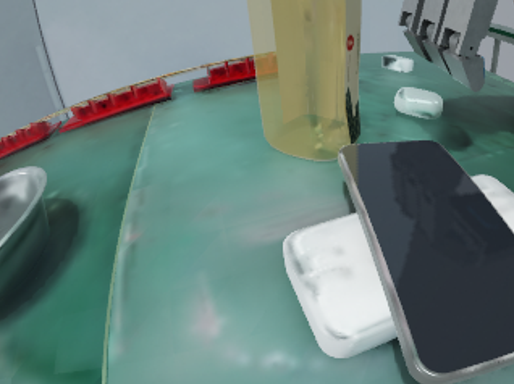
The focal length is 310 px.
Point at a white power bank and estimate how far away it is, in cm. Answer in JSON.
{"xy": [341, 288], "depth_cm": 12.8}
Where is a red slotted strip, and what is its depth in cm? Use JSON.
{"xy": [91, 110], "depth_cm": 39.3}
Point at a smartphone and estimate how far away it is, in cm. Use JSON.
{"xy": [456, 275], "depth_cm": 11.5}
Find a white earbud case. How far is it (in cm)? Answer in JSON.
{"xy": [424, 107], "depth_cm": 29.1}
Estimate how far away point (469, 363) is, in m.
0.087
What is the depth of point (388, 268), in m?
0.121
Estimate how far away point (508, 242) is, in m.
0.125
